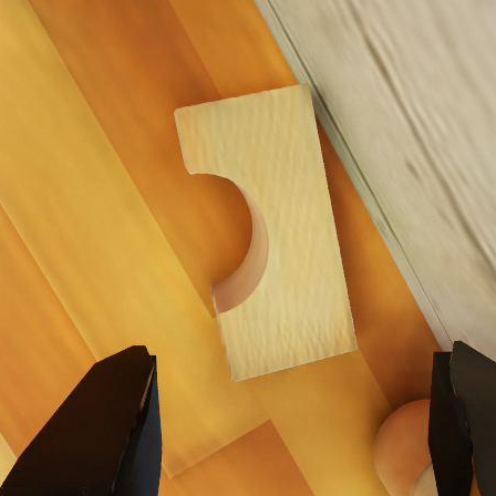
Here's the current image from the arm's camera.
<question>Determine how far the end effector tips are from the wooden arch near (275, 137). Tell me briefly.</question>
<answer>approx 0.051 m</answer>
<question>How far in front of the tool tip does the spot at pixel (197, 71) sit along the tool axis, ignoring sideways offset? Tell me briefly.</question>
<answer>Around 0.066 m forward.</answer>
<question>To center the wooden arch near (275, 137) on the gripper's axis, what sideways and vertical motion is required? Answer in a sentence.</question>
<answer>Go 0.004 m left and 0.037 m up.</answer>
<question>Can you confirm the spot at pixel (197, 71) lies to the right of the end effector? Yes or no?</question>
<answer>no</answer>
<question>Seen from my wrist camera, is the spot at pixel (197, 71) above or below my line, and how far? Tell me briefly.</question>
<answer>Target offset 0.042 m up.</answer>
